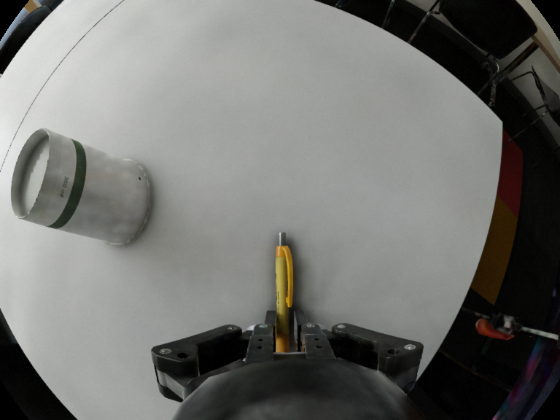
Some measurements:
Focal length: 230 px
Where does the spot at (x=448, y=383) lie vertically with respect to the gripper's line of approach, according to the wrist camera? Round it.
Down by 19 cm.
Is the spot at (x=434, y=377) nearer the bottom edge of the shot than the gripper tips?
Yes.
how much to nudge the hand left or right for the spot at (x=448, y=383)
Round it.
Right by 28 cm.
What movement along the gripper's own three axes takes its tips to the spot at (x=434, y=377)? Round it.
Right by 28 cm / down by 20 cm / forward by 12 cm.
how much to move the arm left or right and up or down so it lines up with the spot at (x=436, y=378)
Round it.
Right by 28 cm / down by 20 cm.
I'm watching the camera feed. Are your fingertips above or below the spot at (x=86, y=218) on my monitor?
Below.
